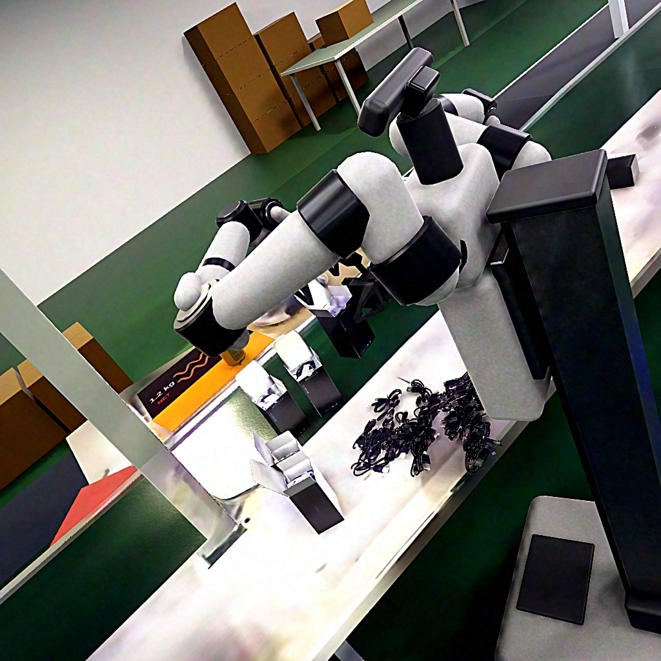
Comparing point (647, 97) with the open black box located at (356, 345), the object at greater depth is point (647, 97).
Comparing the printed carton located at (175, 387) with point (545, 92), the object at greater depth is point (545, 92).
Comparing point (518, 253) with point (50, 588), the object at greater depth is point (50, 588).
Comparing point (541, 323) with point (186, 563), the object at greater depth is point (186, 563).
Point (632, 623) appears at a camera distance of 46.3 in.
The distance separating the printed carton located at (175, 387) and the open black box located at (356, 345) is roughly 31.0 in.
